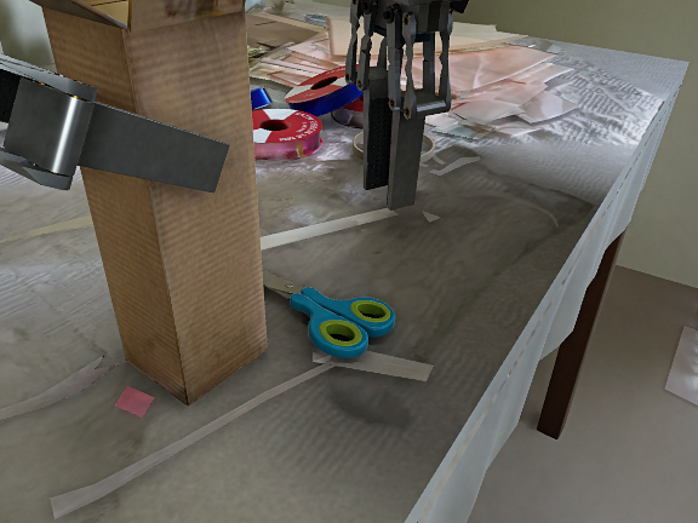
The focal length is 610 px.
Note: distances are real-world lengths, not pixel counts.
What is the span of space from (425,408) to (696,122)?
1503mm

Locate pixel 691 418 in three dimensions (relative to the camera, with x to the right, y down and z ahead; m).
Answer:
(0.725, 0.332, 1.295)

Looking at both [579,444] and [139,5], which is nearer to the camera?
[139,5]

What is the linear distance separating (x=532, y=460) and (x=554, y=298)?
85.6 centimetres

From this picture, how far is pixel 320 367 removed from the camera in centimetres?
33.5

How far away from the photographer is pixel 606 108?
708 millimetres

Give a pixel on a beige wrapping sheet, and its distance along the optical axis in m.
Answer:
[470, 34], 0.880 m

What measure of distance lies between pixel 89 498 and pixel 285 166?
35.5cm

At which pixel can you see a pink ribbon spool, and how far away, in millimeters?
[282, 134], 571 millimeters

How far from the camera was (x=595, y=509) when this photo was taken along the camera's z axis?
43.59 inches

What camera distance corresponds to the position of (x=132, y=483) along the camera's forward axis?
27.3 centimetres

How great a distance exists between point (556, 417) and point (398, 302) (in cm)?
94.5

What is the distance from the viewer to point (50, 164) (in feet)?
0.571

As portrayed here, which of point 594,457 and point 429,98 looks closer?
point 429,98

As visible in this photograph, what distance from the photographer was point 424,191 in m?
0.521

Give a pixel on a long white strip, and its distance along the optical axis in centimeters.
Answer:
(343, 224), 46.5 centimeters

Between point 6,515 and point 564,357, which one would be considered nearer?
point 6,515

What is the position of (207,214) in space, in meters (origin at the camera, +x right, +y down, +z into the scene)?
(-0.063, -0.021, 0.272)

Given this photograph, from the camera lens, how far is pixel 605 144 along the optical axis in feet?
2.022

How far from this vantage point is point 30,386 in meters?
0.321

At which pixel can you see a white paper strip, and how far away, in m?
(411, 367), 0.336 m
